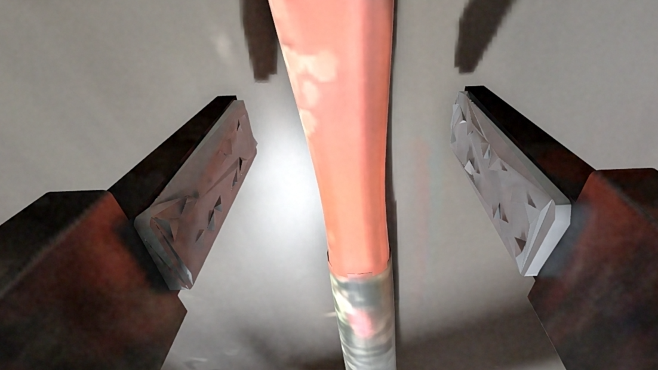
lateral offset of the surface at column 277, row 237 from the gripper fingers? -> Left 1.2 in.
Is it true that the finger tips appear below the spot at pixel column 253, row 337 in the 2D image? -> No.
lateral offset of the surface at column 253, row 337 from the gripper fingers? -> Left 2.2 in.
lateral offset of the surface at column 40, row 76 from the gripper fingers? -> Left 3.4 in.
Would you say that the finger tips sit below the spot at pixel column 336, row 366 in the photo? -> No.
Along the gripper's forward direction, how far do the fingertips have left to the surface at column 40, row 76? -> 0.7 in.
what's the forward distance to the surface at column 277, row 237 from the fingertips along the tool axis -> 0.7 in.
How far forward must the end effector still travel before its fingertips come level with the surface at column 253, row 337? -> 0.7 in.
